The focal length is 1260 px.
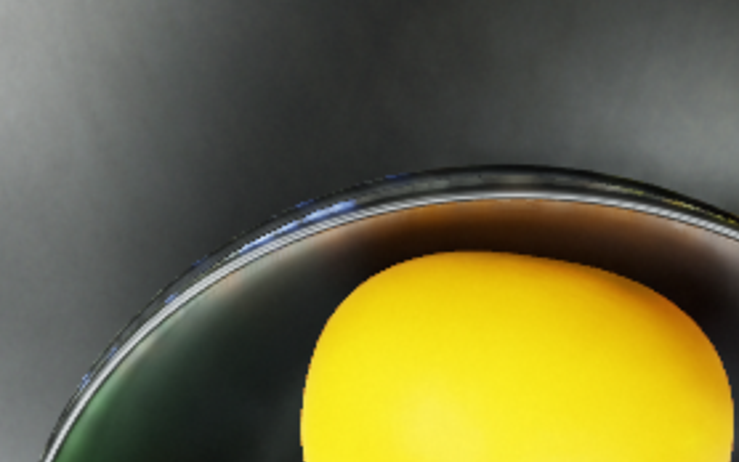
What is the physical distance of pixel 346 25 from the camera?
26.9cm

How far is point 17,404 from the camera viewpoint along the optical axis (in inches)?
11.16

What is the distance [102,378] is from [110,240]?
0.081 metres

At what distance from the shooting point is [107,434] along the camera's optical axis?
0.748ft

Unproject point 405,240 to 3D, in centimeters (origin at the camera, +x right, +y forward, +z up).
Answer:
(0.7, 24.0, -0.2)

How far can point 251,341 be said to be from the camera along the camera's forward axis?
0.249 meters

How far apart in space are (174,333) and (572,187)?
0.254 ft

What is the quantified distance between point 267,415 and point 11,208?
7.3 centimetres

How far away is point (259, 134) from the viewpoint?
273 millimetres

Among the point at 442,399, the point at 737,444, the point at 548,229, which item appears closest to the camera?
the point at 442,399

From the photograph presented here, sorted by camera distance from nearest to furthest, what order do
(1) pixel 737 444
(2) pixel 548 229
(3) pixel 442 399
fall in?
(3) pixel 442 399 → (2) pixel 548 229 → (1) pixel 737 444

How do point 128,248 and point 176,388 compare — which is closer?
point 176,388

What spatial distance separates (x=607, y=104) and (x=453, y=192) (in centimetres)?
9.5

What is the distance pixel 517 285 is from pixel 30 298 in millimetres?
127

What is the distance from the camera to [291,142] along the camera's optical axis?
27.3 cm

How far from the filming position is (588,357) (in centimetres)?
19.2

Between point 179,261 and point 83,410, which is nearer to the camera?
point 83,410

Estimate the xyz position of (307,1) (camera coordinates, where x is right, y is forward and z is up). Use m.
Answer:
(-0.013, 0.267, 0.049)

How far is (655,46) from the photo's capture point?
0.887 ft

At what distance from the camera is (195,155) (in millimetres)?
273

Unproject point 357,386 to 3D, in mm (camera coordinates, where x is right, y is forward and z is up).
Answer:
(-2, 199, -24)

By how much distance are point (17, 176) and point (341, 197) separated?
0.321 feet

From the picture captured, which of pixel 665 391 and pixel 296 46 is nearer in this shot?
pixel 665 391
